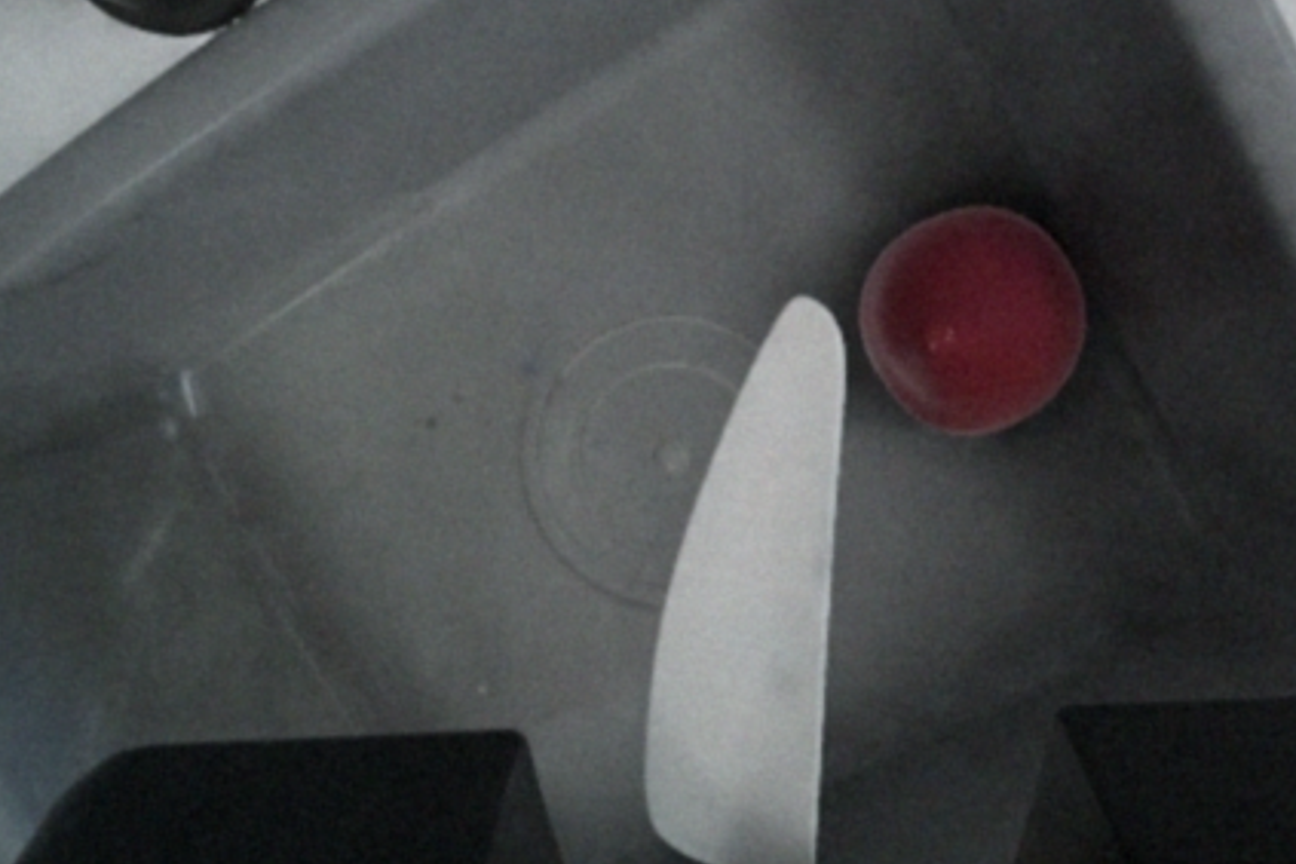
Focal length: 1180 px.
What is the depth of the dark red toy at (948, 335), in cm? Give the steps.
True size ≈ 3.9 cm
Edges: (882, 380), (1065, 258)
Size in the image = √((1065 - 882)² + (380 - 258)²) = 220 px
Distance from the camera = focal length · true size / size in the image = 1180 · 3.9 / 220 = 20.9 cm
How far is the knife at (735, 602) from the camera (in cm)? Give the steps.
True size ≈ 2.2 cm
Edges: (665, 601), (829, 605)
Size in the image = √((829 - 665)² + (605 - 601)²) = 164 px
Distance from the camera = focal length · true size / size in the image = 1180 · 2.2 / 164 = 15.8 cm
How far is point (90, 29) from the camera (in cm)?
17.7
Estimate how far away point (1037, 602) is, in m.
0.241
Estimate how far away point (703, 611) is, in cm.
15.6
